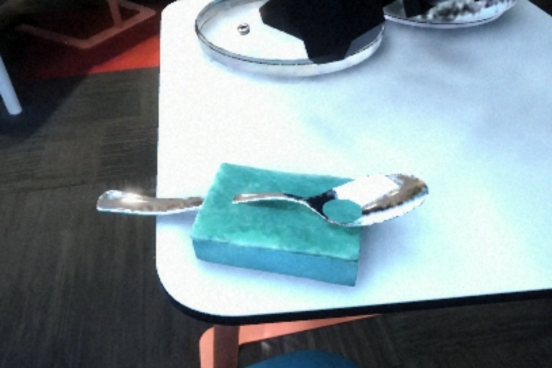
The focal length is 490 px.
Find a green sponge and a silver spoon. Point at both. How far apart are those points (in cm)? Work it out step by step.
Green sponge: pixel (309, 243), depth ~ 22.9 cm
Silver spoon: pixel (377, 204), depth ~ 24.2 cm
Offset in the image plane ~ 4.0 cm
Depth offset = 24.2 - 22.9 = 1.3 cm
Total distance = sqrt(offset in the image plane**2 + depth offset**2) = sqrt(4.0**2 + 1.3**2) = 4.2 cm
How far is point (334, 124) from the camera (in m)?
0.333
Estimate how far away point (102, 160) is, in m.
1.329
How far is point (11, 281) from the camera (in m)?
1.034
